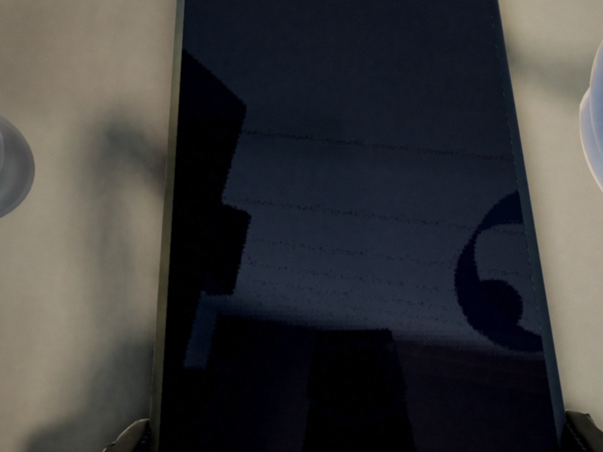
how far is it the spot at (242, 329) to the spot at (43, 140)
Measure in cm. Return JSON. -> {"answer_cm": 7.9}
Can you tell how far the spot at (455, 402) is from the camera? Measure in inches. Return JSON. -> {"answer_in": 3.5}
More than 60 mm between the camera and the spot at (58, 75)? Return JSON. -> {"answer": true}
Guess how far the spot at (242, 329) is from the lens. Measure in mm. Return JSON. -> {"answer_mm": 97}
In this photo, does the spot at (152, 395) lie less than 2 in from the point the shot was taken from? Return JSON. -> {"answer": false}
